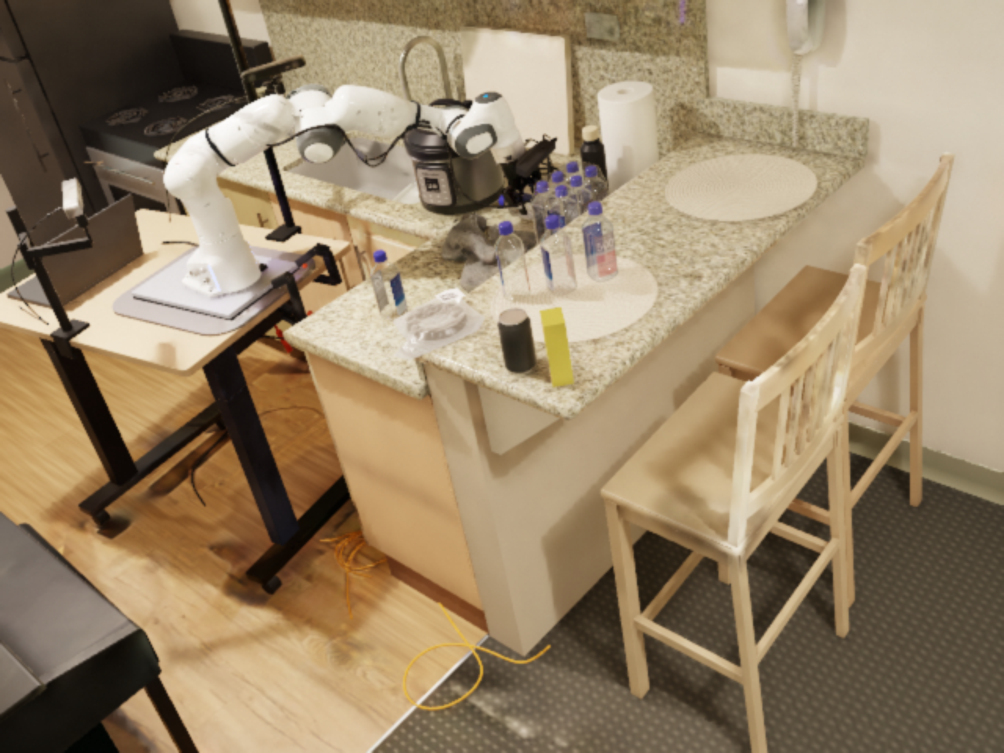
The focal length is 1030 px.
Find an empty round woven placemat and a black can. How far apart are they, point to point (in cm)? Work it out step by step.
Empty round woven placemat: pixel (750, 181), depth ≈ 259.6 cm
Black can: pixel (518, 349), depth ≈ 203.1 cm
Offset across the image ≈ 73.5 cm
Depth offset = 259.6 − 203.1 = 56.5 cm
Total distance = √(offset across the image² + depth offset²) = √(73.5² + 56.5²) = 92.7 cm
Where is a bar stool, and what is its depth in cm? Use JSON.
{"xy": [717, 491], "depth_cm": 212.8}
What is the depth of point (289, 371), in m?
4.05
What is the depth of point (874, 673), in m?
2.51
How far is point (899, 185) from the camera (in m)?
2.60
